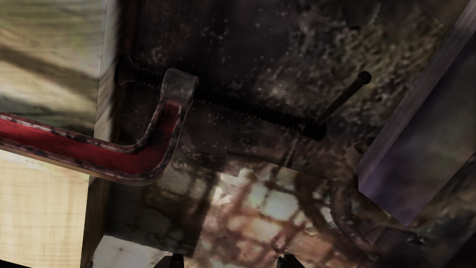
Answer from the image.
(1) how far left right up down to get on the surface at (341, 97)
(in inches)
Solution: right 2.0 / up 1.1
(2) How far off is the red clamp at (155, 159) from the hand's fingertips (inches)? Number only.
Solution: 3.5
(3) Estimate the distance between the fingertips and the surface at (436, 138). (in inches) Number only.
Solution: 5.9
(4) How far must the jaws travel forward to reach the level of the surface at (341, 97) (inches)? Number only.
Solution: 3.2
(5) Should the end effector go left or right so it's aligned with the surface at (46, 187)?
Solution: left
(6) I need the approach-axis distance from the fingertips to the surface at (46, 187). (in inches) Number only.
Solution: 3.9
